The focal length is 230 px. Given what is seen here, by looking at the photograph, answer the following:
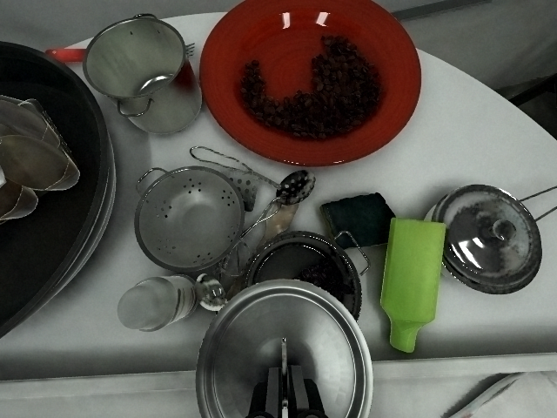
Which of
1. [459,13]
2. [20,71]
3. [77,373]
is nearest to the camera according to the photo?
[77,373]

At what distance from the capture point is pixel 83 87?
0.221 metres

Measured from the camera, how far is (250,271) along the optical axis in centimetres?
19.9

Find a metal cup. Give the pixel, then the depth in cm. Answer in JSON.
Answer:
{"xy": [146, 95], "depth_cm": 20.8}

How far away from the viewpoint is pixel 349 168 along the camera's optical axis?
0.264 meters

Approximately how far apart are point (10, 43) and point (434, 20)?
0.824 m

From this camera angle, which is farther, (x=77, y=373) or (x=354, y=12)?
(x=354, y=12)

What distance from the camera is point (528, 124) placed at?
0.279 meters

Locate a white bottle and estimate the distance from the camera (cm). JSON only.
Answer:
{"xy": [168, 307], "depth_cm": 17.3}

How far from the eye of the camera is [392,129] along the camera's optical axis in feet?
0.820

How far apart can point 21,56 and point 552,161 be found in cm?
58.9

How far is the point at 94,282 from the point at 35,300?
61mm

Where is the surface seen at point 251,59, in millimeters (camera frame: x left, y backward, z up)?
(35, -301, 192)

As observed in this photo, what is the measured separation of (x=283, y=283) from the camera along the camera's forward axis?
5.69 inches

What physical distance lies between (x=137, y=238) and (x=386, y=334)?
0.797 feet

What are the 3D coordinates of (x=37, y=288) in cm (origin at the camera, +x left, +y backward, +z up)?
(23.3, -22.6, -7.7)

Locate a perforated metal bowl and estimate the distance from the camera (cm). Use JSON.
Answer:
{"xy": [203, 223], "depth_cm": 23.9}

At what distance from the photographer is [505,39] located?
29.30 inches

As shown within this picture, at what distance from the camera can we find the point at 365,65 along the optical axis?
0.298 meters

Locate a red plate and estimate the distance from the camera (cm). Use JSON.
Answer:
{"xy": [228, 45], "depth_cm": 28.5}

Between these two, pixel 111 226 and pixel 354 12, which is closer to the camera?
pixel 111 226
